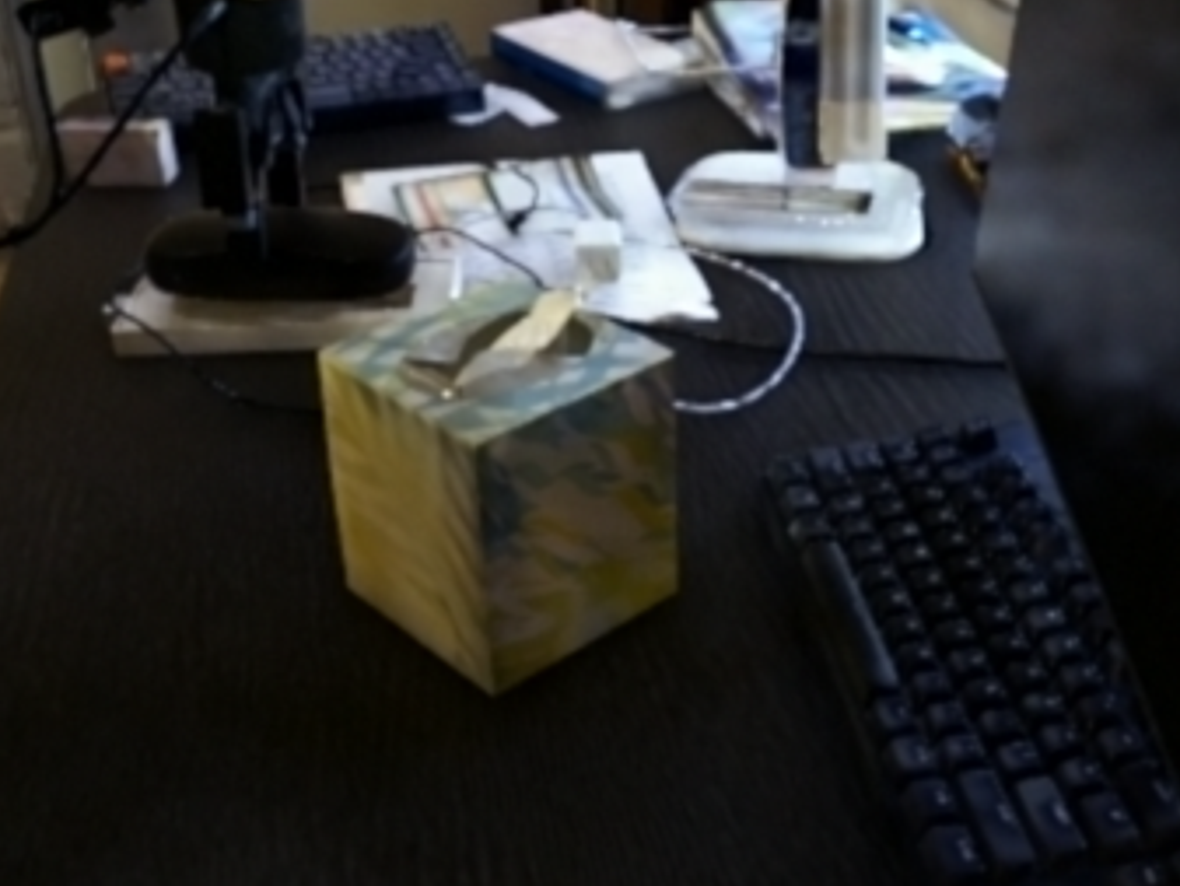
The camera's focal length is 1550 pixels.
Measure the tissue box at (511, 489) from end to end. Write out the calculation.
Real span ≈ 18.2 cm
Opposite edges: (488, 284), (532, 675)
Apparent span = √((532 − 488)² + (675 − 284)²) = 393 px
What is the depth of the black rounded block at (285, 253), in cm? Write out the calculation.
Real span ≈ 16.8 cm
Opposite edges: (143, 253), (415, 253)
Apparent span = 415 − 143 = 272 px
Depth = focal length × real span ÷ apparent span = 1550 × 16.8 ÷ 272 = 95.7 cm
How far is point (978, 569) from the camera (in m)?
0.69
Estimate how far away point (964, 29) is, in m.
1.71
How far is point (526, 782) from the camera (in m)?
0.62
